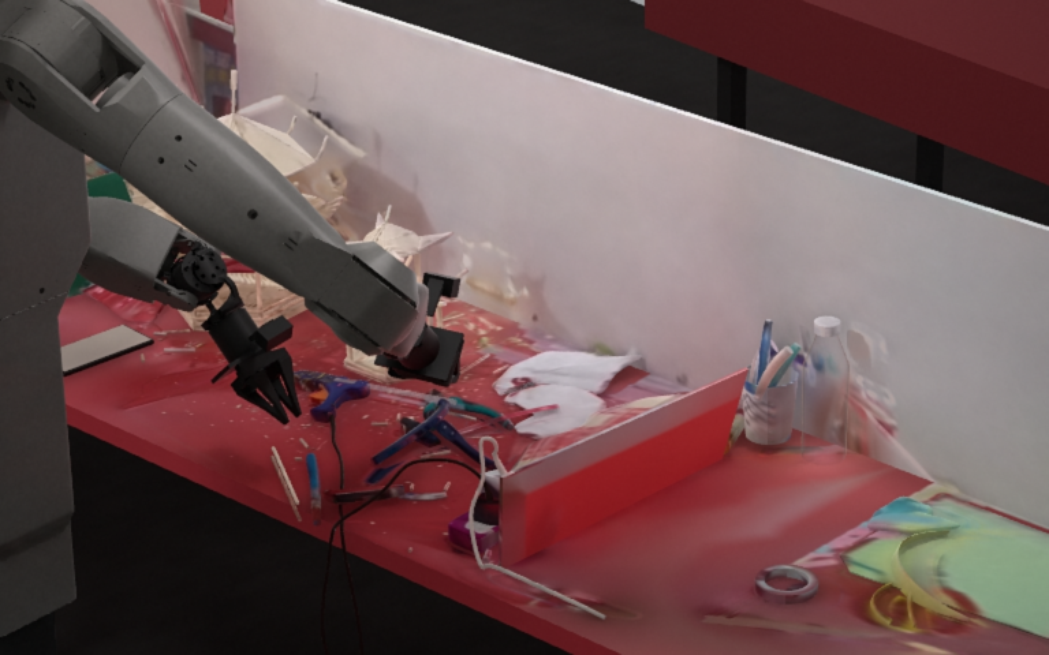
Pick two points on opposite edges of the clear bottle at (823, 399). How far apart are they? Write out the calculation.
Actual size: about 5.9 cm
Opposite edges: (801, 399), (847, 401)
Size in the image = sqrt((847 - 801)^2 + (401 - 399)^2) = 46 px
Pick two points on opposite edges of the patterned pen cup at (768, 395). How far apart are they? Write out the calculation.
Actual size: about 13.3 cm
Opposite edges: (762, 444), (775, 344)
Size in the image = sqrt((775 - 762)^2 + (444 - 344)^2) = 101 px
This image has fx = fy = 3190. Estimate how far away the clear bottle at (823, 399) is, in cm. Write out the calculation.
Depth = focal length * actual size / size in the image = 3190 * 5.9 / 46 = 409.2 cm
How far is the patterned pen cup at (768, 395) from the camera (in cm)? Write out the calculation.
Depth = focal length * actual size / size in the image = 3190 * 13.3 / 101 = 420.1 cm
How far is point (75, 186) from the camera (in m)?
3.728
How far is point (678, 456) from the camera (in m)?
4.071
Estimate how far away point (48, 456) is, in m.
3.815
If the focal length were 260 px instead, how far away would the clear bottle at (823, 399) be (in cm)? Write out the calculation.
Depth = focal length * actual size / size in the image = 260 * 5.9 / 46 = 33.3 cm
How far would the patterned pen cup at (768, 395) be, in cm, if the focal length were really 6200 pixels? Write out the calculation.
Depth = focal length * actual size / size in the image = 6200 * 13.3 / 101 = 816.4 cm
